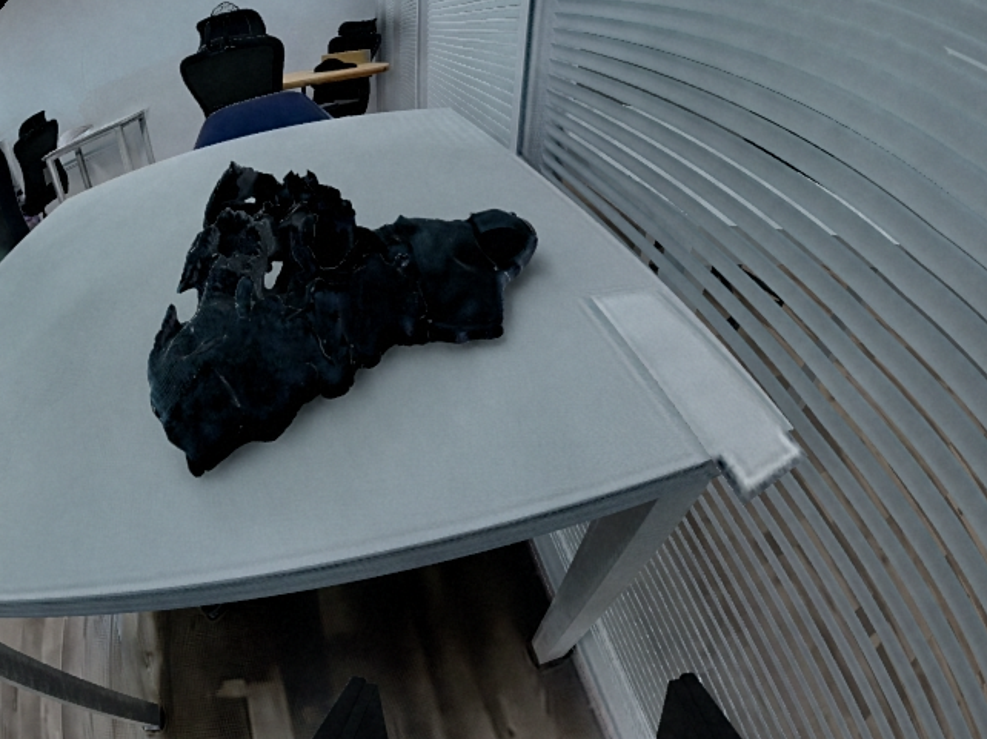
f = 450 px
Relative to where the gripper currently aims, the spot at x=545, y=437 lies 15 mm to the right and 53 mm up.
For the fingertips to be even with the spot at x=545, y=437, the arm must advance 146 mm.
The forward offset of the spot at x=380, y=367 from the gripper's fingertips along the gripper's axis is 176 mm.
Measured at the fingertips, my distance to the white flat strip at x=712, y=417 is 211 mm.
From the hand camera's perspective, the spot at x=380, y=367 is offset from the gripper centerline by 91 mm up.
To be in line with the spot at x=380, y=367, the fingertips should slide 82 mm to the left.
